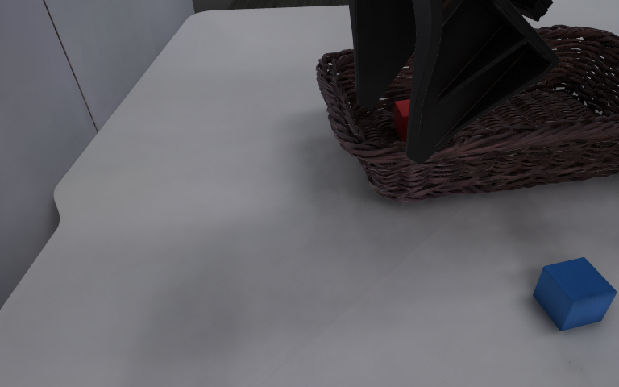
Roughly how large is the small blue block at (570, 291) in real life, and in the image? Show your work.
Actual span ≈ 4.6 cm
Endpoints: (546, 266), (598, 321)
Span in the image = sqrt((598 - 546)^2 + (321 - 266)^2) = 76 px
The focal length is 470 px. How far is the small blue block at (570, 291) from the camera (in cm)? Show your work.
Depth = focal length * actual span / span in the image = 470 * 4.6 / 76 = 28.4 cm
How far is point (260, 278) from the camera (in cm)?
33.5
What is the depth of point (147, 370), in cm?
28.5
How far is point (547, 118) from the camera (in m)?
0.44
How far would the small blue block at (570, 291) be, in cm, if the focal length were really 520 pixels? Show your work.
Depth = focal length * actual span / span in the image = 520 * 4.6 / 76 = 31.5 cm
